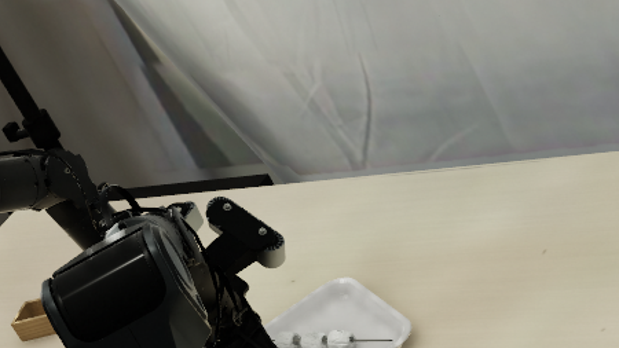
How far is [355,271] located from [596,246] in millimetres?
314

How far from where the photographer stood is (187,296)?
4.292ft

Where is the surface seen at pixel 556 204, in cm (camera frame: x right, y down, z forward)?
(27.6, 3.4, 205.9)

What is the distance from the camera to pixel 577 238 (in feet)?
6.498

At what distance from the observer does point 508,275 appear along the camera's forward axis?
6.500 ft

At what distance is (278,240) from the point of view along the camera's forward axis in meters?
1.682

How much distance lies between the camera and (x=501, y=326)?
190.6 cm

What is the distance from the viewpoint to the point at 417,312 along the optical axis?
2002 millimetres

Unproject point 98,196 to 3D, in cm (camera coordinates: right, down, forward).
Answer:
(-23.2, 2.4, 204.9)

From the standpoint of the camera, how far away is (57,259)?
99.52 inches

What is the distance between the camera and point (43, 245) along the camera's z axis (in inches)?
101.78

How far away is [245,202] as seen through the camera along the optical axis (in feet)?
7.914

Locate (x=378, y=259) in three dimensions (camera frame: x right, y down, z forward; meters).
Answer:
(0.080, 0.099, 2.136)
